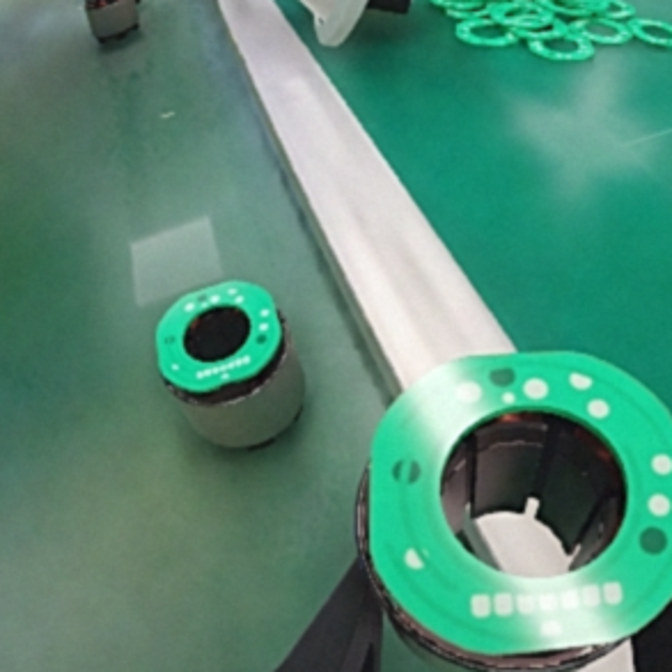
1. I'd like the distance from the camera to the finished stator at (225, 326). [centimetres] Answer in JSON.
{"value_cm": 20.8}
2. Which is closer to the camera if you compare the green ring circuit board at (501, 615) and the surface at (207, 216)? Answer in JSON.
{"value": "green ring circuit board at (501, 615)"}
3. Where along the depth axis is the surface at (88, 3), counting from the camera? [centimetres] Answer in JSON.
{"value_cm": 43.9}
